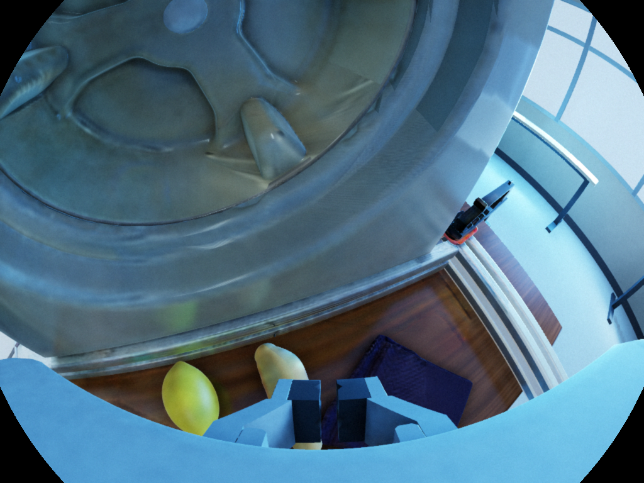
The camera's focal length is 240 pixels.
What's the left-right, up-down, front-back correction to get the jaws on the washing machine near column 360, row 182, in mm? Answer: right by 19, up by 94, forward by 46
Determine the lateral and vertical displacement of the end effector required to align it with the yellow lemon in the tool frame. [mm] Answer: left by 81, down by 46
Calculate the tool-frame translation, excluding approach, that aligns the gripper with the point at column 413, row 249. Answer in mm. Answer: right by 73, up by 60
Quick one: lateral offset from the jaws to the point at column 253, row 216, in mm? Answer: left by 42
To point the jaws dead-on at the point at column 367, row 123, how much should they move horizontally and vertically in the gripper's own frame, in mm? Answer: right by 22, up by 125
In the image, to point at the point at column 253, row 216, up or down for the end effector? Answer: up
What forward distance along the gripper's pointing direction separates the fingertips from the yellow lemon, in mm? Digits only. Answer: 40
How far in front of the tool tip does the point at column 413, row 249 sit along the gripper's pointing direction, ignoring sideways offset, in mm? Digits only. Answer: 109
